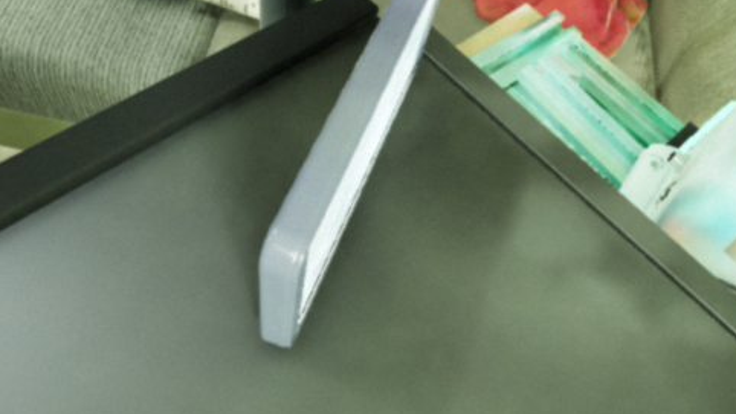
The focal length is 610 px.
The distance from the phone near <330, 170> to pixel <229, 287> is 88 mm.
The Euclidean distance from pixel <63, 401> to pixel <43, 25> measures 935 mm.
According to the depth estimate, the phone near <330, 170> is 180 mm from the camera.
